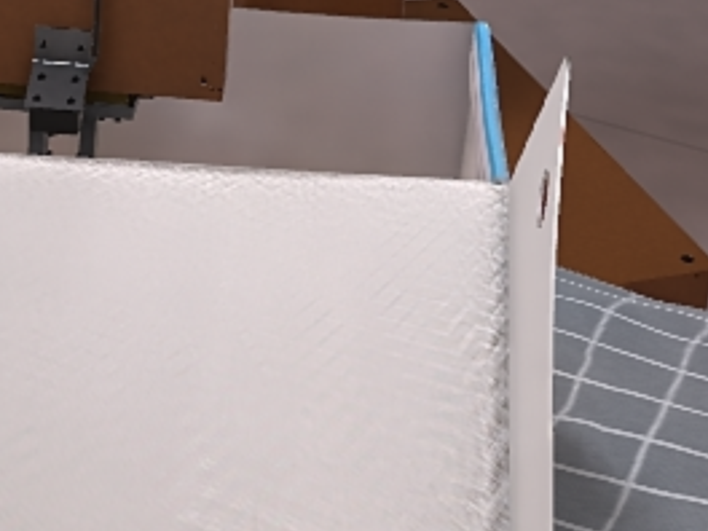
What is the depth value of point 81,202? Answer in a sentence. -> That's 947 mm.
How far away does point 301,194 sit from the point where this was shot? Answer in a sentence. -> I'd estimate 955 mm.
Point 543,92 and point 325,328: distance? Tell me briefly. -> Estimated: 1060 mm.
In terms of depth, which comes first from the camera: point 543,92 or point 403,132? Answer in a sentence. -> The closer one is point 403,132.
